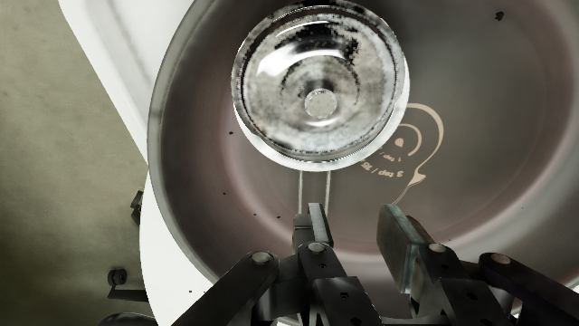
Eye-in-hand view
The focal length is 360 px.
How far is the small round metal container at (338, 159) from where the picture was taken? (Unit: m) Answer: 0.231 metres.
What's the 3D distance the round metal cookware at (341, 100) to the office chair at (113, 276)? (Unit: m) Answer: 1.464 metres.
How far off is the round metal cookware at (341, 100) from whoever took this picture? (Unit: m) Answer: 0.198 metres.
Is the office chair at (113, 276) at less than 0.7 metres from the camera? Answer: No.
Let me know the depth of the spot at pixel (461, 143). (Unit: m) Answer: 0.253 metres.
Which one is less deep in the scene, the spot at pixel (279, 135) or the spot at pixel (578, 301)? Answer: The spot at pixel (578, 301).
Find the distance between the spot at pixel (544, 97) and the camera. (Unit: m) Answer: 0.233 metres.
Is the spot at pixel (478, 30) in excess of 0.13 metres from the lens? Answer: Yes.
